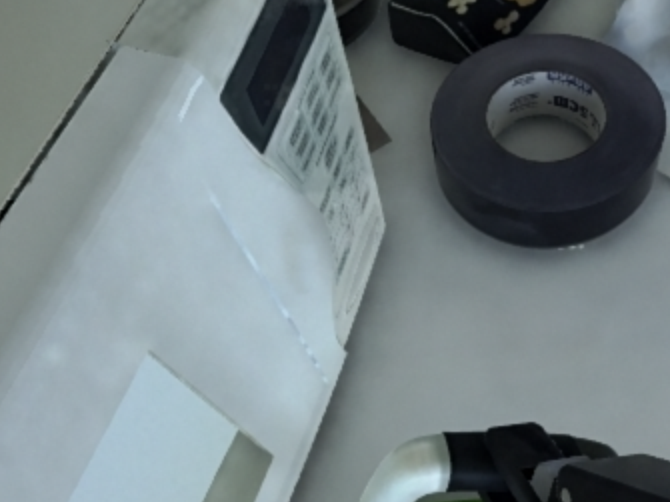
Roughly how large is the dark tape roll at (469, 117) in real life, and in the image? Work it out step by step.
Physical span ≈ 14.6 cm
Edge pixels: (432, 142), (663, 142)
Span in pixels = 663 − 432 = 231 px
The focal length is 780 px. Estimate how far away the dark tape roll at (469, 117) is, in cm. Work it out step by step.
Distance = focal length × physical span ÷ span in pixels = 780 × 14.6 ÷ 231 = 49.3 cm
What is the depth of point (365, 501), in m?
0.271
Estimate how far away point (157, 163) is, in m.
0.237
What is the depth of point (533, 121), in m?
0.578
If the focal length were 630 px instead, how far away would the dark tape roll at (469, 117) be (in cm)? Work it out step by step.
Distance = focal length × physical span ÷ span in pixels = 630 × 14.6 ÷ 231 = 39.8 cm
